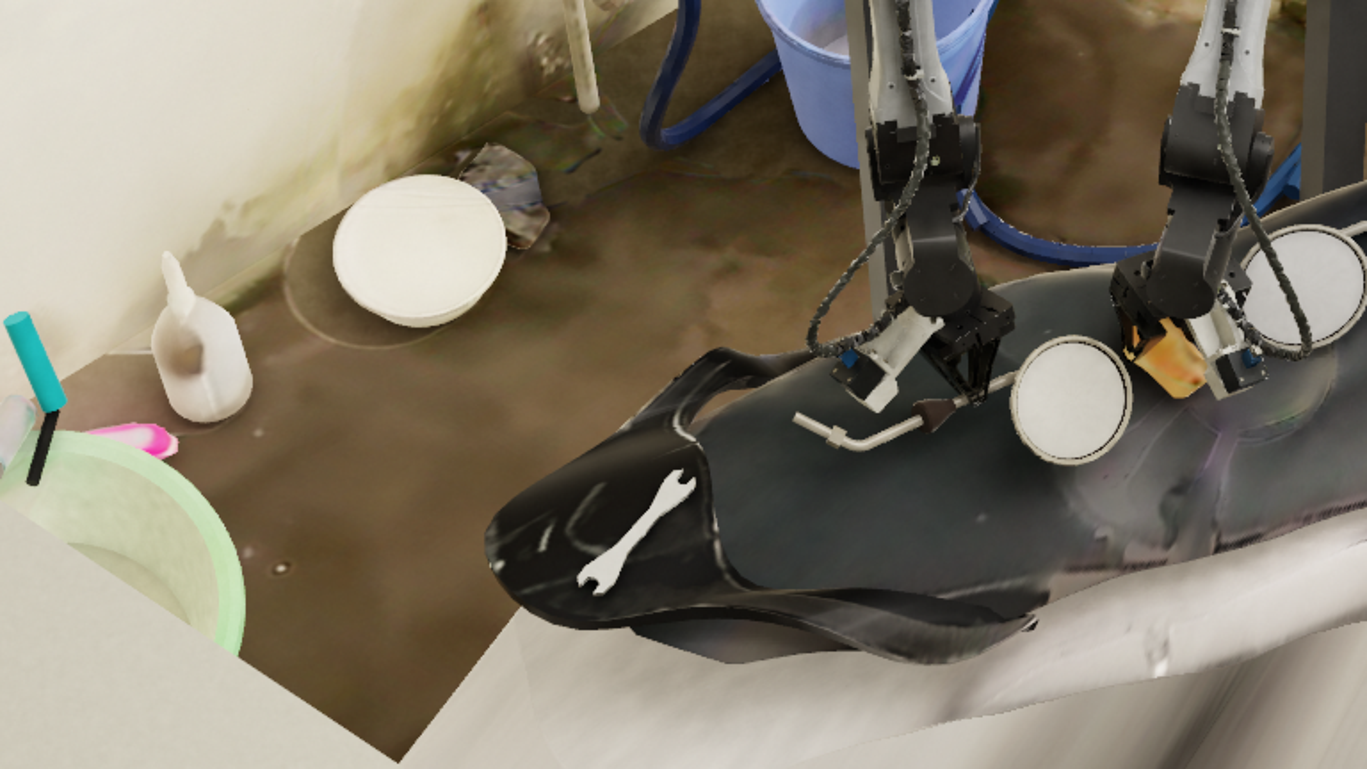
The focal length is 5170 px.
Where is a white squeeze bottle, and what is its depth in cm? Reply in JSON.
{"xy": [191, 335], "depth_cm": 525.6}
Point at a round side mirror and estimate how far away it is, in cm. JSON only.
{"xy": [1079, 428], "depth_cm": 421.8}
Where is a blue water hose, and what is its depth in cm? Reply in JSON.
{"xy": [675, 137], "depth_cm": 546.1}
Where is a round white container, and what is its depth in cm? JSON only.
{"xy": [387, 235], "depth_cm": 541.6}
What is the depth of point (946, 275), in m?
4.081
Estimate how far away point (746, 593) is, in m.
4.185
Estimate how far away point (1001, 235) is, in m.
5.388
